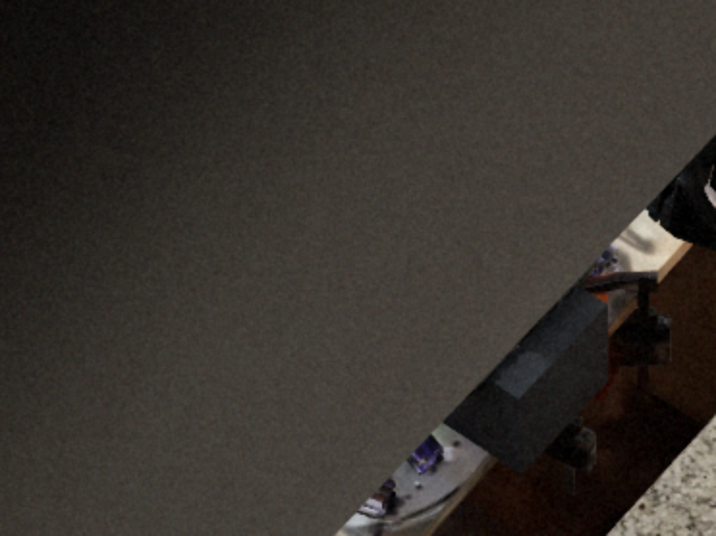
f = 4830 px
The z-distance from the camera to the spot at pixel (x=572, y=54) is 8.8 feet.
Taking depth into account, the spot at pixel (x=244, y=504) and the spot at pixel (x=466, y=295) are 0.6 feet apart.
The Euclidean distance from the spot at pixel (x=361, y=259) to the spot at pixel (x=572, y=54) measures 0.6 feet.
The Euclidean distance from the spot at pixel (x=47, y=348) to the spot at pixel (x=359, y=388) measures 1.2 feet.
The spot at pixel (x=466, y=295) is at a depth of 9.0 feet.
